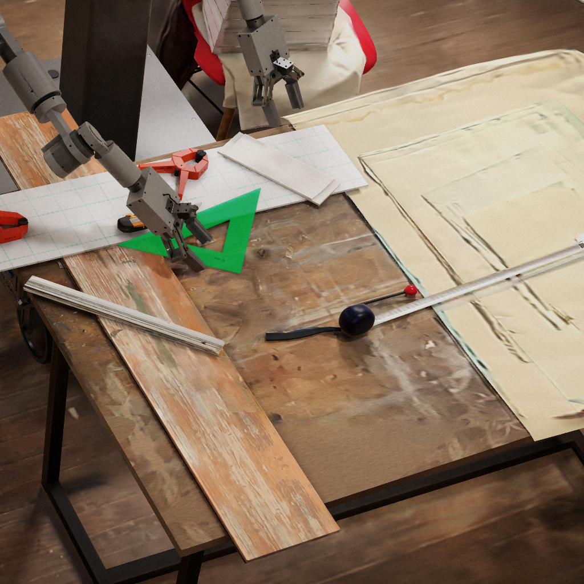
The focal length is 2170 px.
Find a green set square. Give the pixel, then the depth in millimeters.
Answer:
[244,205], 4334 millimeters

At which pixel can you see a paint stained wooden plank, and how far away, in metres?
(219, 445), 3.879 metres

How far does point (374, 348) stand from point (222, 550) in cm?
70.3

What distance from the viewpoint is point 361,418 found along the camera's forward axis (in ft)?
13.066

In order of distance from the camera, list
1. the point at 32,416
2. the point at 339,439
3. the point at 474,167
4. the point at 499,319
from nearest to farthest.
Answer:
the point at 339,439 < the point at 499,319 < the point at 474,167 < the point at 32,416

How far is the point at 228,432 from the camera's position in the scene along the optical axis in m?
3.903

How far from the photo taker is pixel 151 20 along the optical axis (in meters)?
5.221

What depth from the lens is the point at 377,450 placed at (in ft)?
12.898

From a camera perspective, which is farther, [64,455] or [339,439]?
[64,455]

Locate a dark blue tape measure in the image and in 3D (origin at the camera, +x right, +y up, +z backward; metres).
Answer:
[353,326], at (0.116, -0.065, -4.095)

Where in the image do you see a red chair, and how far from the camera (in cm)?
(207,59), 509.0 cm

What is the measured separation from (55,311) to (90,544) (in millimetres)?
672

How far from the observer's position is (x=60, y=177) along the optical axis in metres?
4.032

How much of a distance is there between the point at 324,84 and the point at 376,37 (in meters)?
0.910

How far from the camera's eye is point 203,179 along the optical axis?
4378mm

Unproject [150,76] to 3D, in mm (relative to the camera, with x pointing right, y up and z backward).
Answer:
(-327, 501, -5034)

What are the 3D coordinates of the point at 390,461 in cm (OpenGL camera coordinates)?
(17.9, -30.6, -391.7)

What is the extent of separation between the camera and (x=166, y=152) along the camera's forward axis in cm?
485.0

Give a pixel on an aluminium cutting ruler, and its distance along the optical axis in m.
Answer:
(202, 340), 4.053 m

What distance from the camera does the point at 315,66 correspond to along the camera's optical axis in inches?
201.38

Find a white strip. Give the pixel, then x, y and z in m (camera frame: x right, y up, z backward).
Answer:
(302, 178), at (0.021, 0.230, -4.407)

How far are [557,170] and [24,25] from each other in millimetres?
1842

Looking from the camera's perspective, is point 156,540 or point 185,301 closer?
point 185,301
